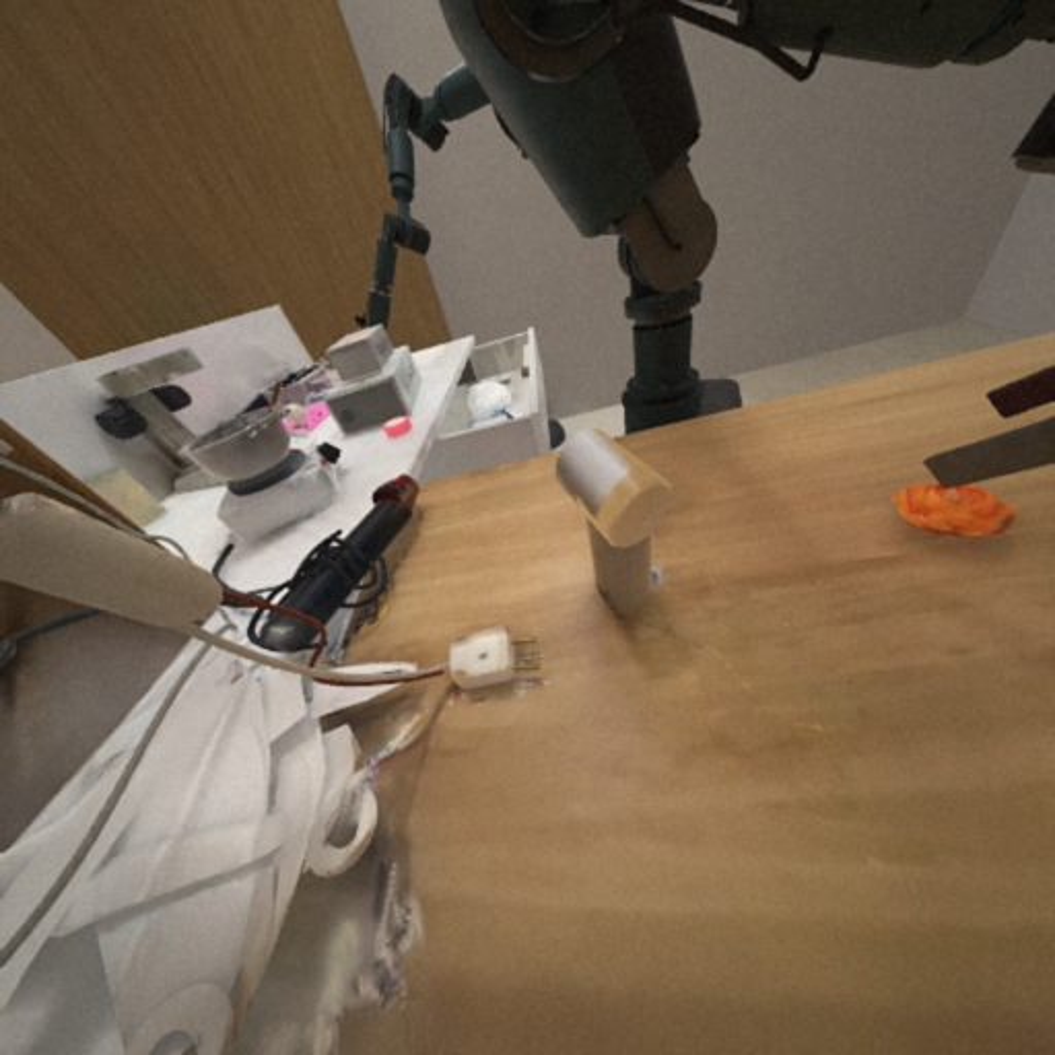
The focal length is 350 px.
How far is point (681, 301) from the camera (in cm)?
55.9
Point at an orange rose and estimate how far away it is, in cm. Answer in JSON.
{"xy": [979, 505], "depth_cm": 22.1}
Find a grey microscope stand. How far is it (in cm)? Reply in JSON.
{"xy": [147, 409], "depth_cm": 64.8}
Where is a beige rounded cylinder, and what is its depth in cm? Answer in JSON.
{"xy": [134, 577], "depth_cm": 10.1}
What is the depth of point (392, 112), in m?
0.79
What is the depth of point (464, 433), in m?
0.64
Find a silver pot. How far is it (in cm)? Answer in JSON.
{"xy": [262, 441], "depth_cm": 43.1}
